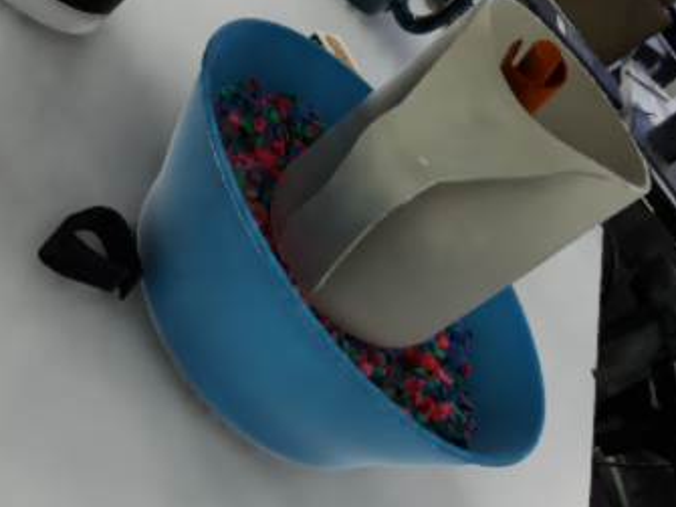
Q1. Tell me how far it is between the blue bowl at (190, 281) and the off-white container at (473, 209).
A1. Approx. 8.6 cm

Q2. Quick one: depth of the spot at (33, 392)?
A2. Approx. 25.7 cm

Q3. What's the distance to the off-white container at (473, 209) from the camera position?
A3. Approx. 28.5 cm

